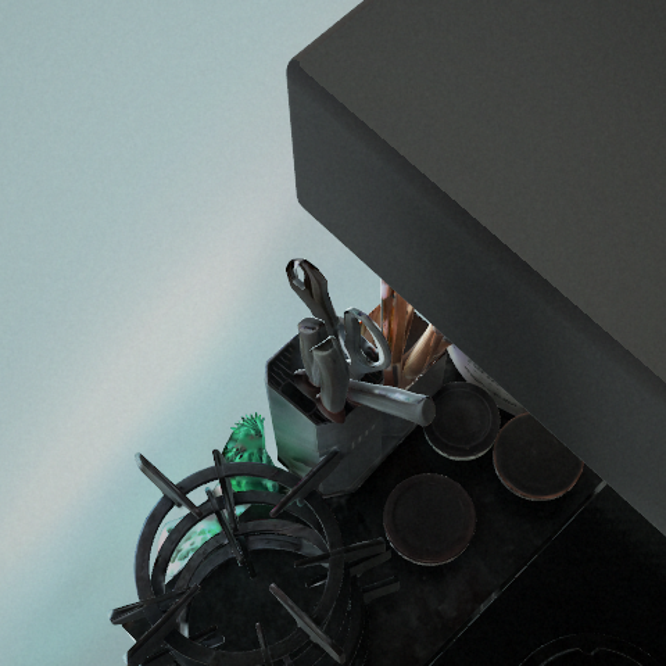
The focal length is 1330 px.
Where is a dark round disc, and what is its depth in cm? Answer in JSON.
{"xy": [432, 529], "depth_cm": 114.1}
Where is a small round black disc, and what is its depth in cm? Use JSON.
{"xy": [475, 433], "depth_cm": 117.0}
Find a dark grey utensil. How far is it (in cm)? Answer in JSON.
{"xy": [321, 310], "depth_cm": 96.2}
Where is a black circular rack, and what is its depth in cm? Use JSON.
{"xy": [169, 629], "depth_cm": 102.9}
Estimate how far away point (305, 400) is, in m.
1.015
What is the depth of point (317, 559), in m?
1.056
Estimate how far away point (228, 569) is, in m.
1.164
